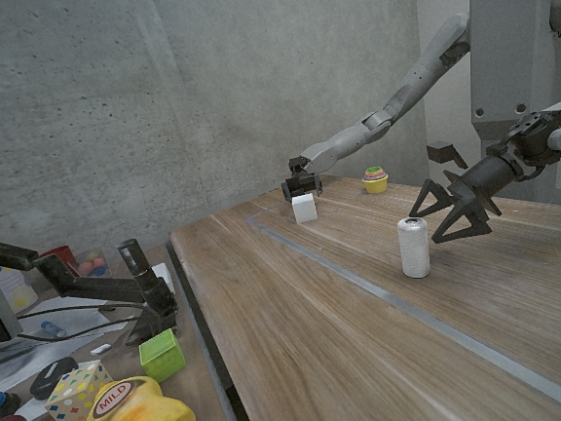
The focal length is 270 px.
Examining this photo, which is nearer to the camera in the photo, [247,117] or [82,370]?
[82,370]

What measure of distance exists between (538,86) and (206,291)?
41.89 inches

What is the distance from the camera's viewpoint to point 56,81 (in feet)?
2.980

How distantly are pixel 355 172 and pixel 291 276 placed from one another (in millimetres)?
1068

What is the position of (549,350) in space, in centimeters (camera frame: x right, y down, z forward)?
(32.0, 16.6, 29.3)

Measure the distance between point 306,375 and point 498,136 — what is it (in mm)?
1016

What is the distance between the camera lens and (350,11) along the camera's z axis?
130.6 centimetres

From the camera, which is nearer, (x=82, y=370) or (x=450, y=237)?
(x=450, y=237)

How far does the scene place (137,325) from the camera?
63.2cm

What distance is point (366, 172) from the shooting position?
90.6 centimetres

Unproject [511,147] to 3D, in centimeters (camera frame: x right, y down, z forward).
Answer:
(80.2, -21.6, 86.7)

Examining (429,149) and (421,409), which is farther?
(429,149)

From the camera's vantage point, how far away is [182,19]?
1.018 meters

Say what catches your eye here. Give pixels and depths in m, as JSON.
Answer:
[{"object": "white string spool", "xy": [413, 240], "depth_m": 0.441}, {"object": "white cube", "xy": [302, 209], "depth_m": 0.829}, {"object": "green cube", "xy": [160, 363], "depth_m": 0.471}, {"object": "clear container", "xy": [99, 259], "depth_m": 0.915}]

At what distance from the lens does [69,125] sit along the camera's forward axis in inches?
37.09

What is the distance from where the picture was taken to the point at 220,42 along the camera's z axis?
3.560ft

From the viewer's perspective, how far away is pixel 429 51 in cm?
99.6

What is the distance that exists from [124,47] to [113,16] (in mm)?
90
